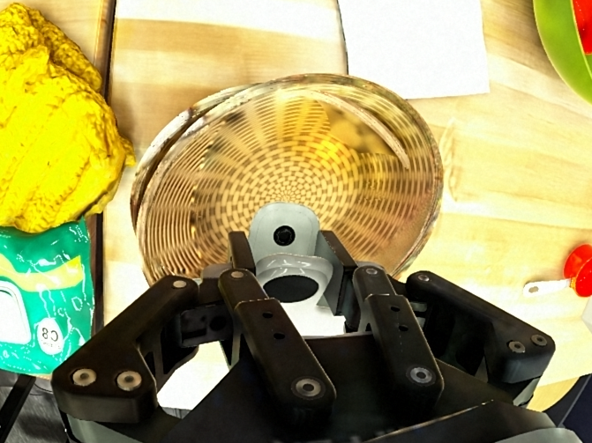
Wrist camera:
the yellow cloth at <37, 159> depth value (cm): 24.6
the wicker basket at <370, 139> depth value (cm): 28.0
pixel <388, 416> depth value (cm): 7.5
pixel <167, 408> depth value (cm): 129.7
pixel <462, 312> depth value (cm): 11.6
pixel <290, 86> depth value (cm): 22.4
